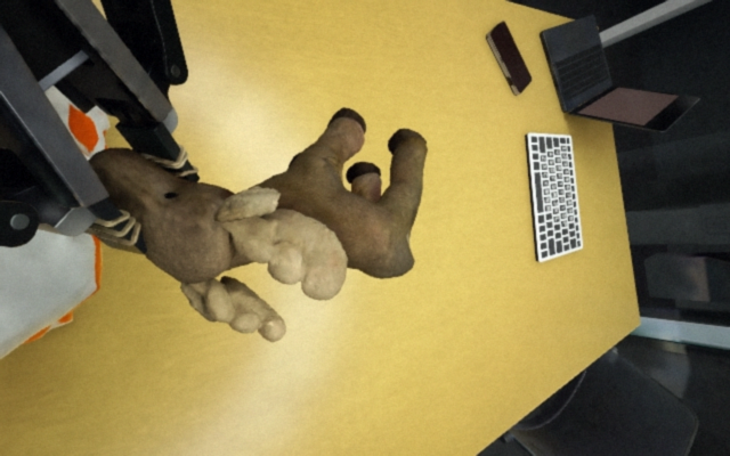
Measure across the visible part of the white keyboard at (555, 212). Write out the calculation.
True size ~ 29.6 cm
Opposite edges: (548, 134), (559, 256)
Size in pixels = sqrt((559 - 548)**2 + (256 - 134)**2) = 122 px
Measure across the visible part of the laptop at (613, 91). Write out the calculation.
True size ~ 36.9 cm
Opposite edges: (539, 33), (665, 132)
Size in pixels = sqrt((665 - 539)**2 + (132 - 33)**2) = 160 px
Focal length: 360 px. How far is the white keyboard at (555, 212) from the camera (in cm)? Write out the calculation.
Depth = focal length * true size / size in pixels = 360 * 29.6 / 122 = 87.3 cm
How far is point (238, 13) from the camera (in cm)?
48.6
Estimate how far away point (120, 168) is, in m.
0.153
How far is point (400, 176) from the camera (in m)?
0.274
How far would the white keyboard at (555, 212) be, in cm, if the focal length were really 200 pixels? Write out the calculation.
Depth = focal length * true size / size in pixels = 200 * 29.6 / 122 = 48.5 cm
